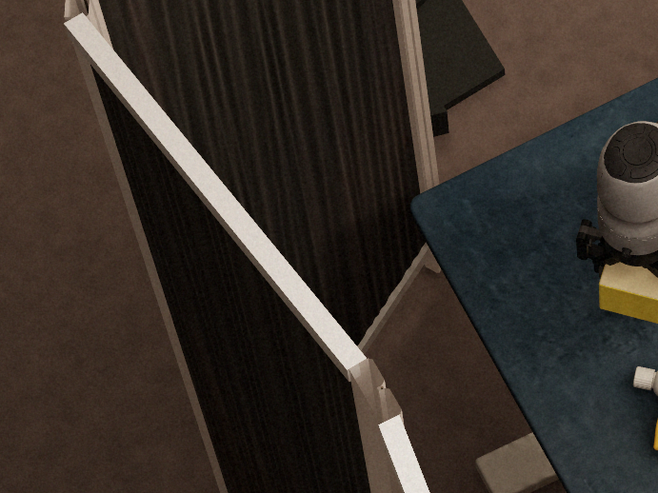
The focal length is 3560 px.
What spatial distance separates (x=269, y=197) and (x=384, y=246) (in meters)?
0.595

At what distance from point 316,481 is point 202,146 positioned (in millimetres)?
401

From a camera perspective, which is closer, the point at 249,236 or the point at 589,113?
the point at 249,236

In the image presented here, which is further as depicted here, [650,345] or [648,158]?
[650,345]

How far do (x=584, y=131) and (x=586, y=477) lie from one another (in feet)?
1.451

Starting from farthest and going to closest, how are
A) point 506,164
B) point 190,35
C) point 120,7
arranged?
1. point 506,164
2. point 190,35
3. point 120,7

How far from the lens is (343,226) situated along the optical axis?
14.786 feet

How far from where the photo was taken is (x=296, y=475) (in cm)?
379.3

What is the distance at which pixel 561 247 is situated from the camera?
4.226 metres

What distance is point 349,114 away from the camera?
14.108 ft

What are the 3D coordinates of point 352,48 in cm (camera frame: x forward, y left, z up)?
(418.9, -2.8, 23.4)

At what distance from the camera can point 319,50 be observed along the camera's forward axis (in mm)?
4068

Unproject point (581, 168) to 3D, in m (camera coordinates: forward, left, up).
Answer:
(4.267, -0.302, 0.093)

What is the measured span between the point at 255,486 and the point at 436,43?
113.9 cm

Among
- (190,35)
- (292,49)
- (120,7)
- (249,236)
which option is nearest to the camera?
(249,236)

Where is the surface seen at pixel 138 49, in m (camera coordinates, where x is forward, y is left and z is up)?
(3.499, 0.187, 0.193)

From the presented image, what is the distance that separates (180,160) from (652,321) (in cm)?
107.9

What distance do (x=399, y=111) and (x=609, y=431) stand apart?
580 millimetres

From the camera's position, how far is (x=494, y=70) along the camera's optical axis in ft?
16.769

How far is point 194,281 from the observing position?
11.787 feet

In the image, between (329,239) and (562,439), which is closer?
(562,439)

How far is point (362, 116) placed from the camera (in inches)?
171.54

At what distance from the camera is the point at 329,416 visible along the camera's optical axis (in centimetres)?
336.6
